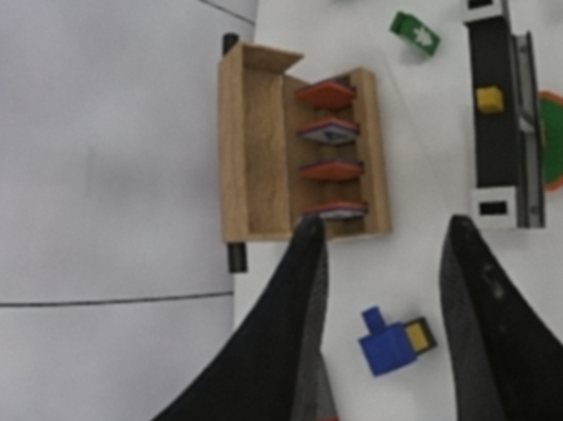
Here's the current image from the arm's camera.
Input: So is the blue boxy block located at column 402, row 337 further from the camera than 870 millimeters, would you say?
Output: No.
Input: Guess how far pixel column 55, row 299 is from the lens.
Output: Roughly 483 millimeters.
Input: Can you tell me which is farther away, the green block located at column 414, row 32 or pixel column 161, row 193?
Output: Pixel column 161, row 193.
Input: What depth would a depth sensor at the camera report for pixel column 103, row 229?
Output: Roughly 527 millimeters.
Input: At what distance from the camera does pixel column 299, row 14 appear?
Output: Roughly 621 millimeters.
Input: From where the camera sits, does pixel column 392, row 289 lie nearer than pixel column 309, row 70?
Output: Yes.
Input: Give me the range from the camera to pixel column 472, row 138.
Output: Roughly 448 millimeters.
